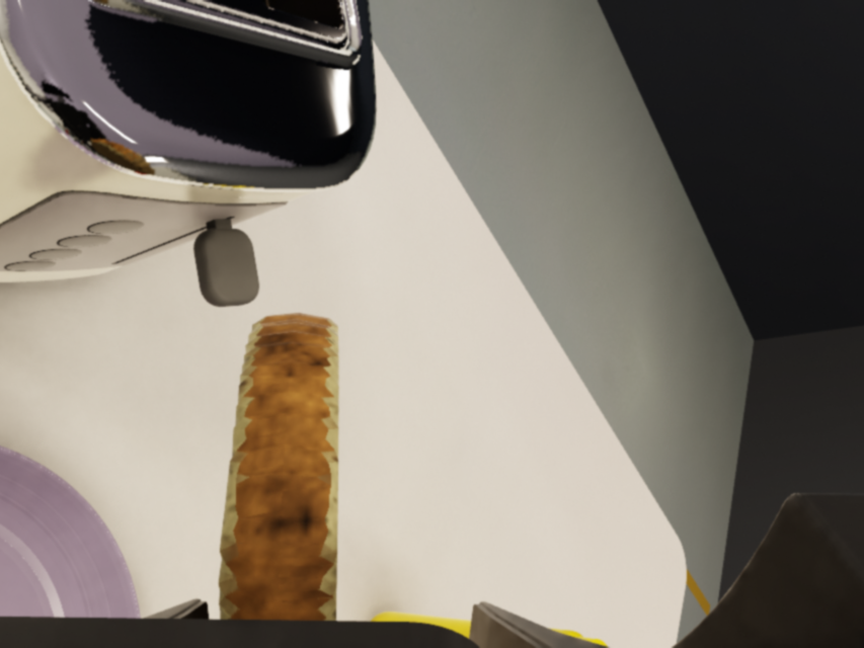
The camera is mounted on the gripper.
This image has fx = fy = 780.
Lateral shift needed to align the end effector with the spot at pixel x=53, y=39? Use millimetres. 72 millimetres left
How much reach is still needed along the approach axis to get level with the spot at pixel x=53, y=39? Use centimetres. 9.7 centimetres
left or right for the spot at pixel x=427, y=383 right
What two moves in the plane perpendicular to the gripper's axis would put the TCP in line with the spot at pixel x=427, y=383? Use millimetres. 53 millimetres right and 193 millimetres down
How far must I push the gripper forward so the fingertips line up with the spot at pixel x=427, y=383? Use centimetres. 37.3 centimetres
